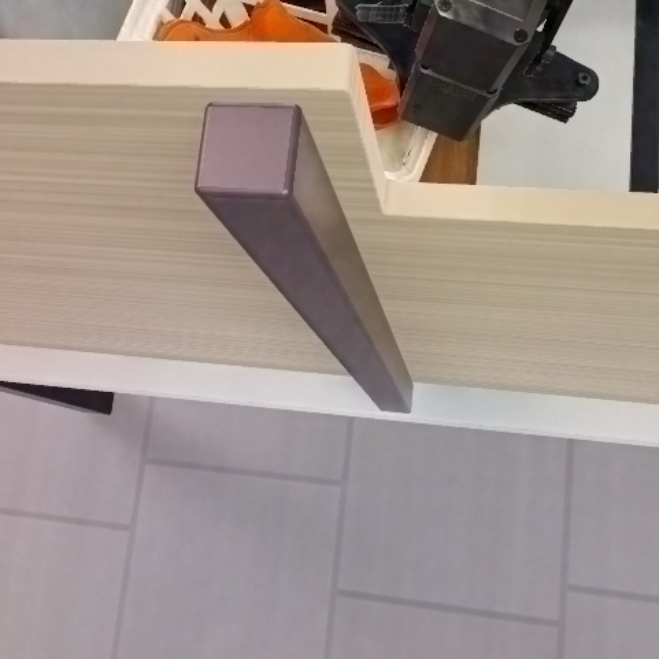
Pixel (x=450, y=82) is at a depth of 28 centimetres.
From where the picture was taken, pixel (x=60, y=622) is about 132 centimetres away.
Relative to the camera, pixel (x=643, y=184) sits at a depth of 35 centimetres.
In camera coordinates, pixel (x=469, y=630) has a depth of 124 centimetres.
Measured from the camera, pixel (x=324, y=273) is 23 centimetres away.
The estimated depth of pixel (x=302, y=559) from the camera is 128 centimetres.
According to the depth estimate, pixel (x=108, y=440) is 136 centimetres from the camera.
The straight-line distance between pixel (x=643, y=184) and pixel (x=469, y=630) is 100 centimetres.
